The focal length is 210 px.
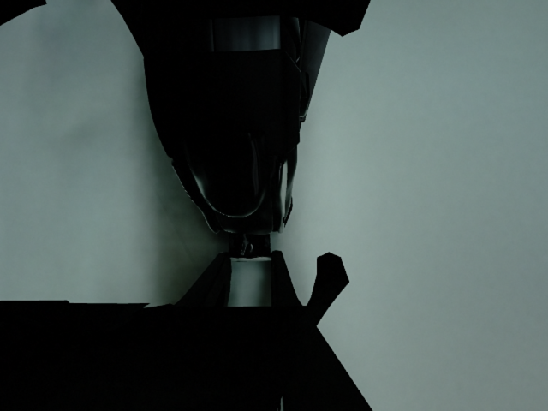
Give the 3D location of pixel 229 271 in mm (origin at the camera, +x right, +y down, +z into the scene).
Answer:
(-23, 34, 109)

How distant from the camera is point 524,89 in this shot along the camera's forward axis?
136 mm

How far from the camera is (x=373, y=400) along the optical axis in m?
0.107

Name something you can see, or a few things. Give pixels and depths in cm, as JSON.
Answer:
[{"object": "black boxy gadget", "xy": [193, 72], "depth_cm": 5.1}]

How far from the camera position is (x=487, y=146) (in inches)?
5.09

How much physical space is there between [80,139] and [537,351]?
0.954ft

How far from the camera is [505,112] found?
0.437 feet

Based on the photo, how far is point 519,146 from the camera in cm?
12.9

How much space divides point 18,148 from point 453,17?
1.007ft

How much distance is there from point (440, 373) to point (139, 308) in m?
0.157

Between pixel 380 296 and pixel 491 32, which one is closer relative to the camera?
pixel 380 296

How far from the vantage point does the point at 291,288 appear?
7.9 centimetres

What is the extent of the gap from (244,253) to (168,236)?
49 mm

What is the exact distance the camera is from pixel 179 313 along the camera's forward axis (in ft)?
0.060

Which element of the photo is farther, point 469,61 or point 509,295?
point 469,61

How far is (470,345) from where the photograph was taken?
11.0 centimetres

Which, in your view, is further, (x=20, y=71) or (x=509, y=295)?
(x=20, y=71)

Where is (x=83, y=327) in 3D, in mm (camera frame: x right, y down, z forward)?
(-12, 7, 13)
